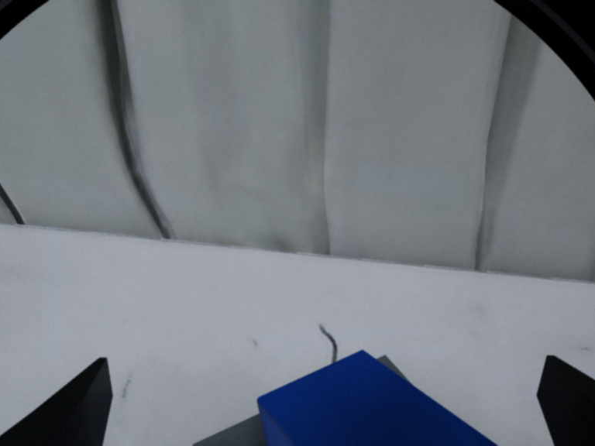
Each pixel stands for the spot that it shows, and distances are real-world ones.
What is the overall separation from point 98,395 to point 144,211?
0.347 meters

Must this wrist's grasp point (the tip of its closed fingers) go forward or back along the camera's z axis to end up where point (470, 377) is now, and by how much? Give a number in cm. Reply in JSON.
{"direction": "forward", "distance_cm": 23.0}

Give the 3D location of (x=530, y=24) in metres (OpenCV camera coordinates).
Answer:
(0.006, -0.005, 0.016)

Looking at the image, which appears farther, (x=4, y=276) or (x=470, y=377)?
(x=4, y=276)

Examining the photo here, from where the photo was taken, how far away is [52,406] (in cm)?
9.0

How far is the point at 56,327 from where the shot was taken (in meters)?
0.364

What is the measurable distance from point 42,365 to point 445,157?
0.285 m

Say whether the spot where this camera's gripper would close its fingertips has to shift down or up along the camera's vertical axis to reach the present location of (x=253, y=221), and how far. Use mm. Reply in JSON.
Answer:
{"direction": "up", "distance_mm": 32}

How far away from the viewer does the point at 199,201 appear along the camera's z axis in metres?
0.420

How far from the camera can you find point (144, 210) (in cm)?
43.4

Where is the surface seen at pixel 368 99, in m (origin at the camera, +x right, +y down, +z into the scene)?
(0.044, -0.078, 0.358)

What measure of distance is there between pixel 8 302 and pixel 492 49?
0.351 metres

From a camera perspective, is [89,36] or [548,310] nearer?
[89,36]

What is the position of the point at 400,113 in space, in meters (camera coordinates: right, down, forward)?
(0.065, -0.069, 0.361)

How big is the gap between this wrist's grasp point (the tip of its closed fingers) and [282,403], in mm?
85

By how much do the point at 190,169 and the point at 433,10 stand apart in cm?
19.3

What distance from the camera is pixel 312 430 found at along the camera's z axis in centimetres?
17.6

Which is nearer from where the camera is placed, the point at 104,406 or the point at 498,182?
the point at 104,406

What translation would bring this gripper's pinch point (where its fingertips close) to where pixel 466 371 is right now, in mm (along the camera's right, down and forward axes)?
(96, 58, 234)

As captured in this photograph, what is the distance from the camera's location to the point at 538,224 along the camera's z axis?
0.396 metres

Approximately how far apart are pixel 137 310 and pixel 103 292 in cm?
3.3

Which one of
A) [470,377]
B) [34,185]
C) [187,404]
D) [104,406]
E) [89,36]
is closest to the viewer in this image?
[104,406]

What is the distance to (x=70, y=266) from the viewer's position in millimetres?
413

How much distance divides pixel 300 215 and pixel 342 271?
0.166 ft

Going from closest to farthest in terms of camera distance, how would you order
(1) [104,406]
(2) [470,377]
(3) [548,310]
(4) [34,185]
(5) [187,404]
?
(1) [104,406]
(5) [187,404]
(2) [470,377]
(3) [548,310]
(4) [34,185]

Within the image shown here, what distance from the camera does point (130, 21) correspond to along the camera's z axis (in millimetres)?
348

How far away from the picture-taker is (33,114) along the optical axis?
0.395 metres
